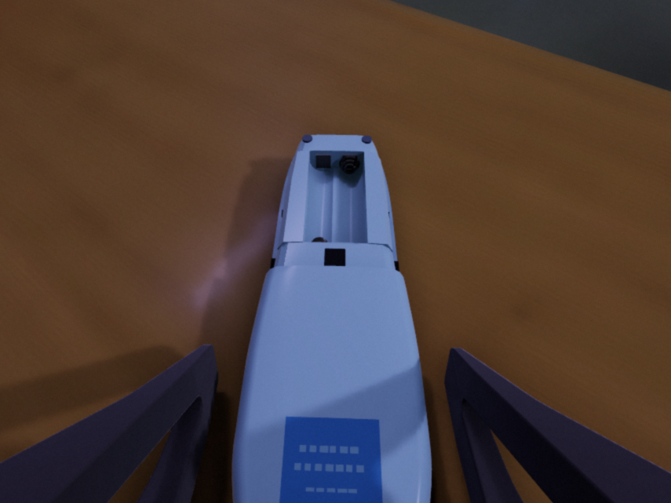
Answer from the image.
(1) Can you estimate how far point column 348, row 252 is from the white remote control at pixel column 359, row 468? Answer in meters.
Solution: around 0.06 meters
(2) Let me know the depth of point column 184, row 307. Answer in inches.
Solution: around 5 inches
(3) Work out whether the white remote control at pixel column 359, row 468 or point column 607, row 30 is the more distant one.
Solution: point column 607, row 30
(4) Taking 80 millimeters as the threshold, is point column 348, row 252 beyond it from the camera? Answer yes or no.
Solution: yes
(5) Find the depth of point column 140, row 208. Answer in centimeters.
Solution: around 16 centimeters
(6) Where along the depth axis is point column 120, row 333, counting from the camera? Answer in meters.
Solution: around 0.13 meters
